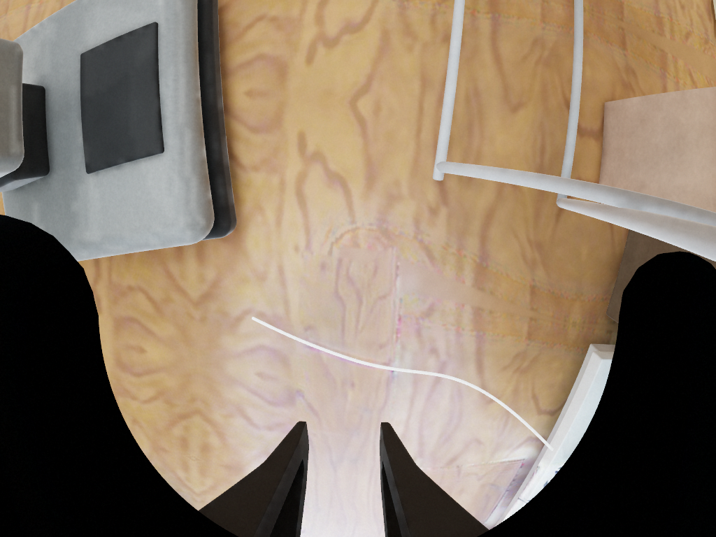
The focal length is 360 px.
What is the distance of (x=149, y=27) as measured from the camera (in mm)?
358

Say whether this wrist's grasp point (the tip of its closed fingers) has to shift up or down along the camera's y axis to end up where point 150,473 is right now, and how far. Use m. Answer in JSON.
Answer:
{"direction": "up", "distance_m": 0.053}

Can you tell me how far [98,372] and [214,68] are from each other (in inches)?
24.01

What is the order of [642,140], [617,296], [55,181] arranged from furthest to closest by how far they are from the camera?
[617,296]
[642,140]
[55,181]

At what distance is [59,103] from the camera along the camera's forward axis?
0.39 metres

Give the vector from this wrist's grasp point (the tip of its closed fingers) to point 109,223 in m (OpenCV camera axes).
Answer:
(-0.369, -0.131, 0.317)

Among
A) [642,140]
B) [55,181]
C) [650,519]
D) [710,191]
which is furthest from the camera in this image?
[642,140]

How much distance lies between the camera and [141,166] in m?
0.42

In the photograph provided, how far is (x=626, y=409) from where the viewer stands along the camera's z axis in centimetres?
1.3

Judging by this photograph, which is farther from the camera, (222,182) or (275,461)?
(222,182)

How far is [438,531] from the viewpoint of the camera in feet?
0.20

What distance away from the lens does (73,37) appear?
35.5 cm

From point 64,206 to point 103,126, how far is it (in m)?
0.15

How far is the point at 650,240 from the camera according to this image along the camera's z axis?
562 millimetres

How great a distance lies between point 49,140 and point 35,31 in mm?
230

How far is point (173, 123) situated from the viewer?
411 millimetres

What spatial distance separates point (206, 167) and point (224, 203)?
7.2cm

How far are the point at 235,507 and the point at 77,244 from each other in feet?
1.91

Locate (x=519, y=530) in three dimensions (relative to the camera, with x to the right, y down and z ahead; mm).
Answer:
(7, 12, 12)

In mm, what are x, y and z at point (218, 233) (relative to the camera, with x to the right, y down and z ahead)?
(-224, -56, 542)

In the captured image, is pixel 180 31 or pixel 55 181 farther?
pixel 55 181

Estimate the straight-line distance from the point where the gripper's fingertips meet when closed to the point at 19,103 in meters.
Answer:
0.48

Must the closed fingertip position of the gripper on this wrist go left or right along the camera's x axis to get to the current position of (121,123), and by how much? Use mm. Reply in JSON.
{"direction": "left", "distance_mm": 328}

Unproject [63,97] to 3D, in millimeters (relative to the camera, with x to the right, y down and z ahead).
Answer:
(-469, -272, 383)

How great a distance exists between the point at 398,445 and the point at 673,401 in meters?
0.10

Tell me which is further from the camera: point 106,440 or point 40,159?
point 40,159

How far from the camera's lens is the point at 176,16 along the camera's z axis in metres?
0.37
